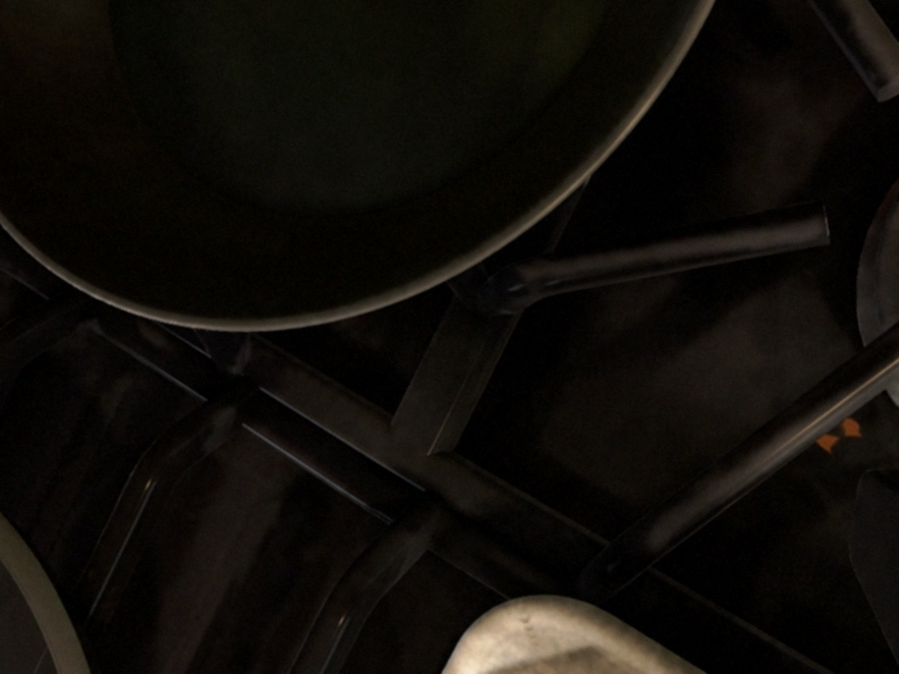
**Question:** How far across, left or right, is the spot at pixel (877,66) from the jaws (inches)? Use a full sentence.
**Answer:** Measured sideways from the fingers, the position of the spot at pixel (877,66) is 3.9 in right.

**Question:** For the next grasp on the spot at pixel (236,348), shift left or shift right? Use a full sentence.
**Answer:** To reach the spot at pixel (236,348), the hand has to go left.

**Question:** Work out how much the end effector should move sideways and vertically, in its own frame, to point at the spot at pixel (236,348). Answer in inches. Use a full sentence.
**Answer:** The sideways and vertical offset from the gripper's axis to the spot at pixel (236,348) is 1.3 in left and 2.0 in down.

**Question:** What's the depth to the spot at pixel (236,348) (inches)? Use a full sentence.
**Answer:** In camera coordinates, the spot at pixel (236,348) has a depth of 11.5 in.

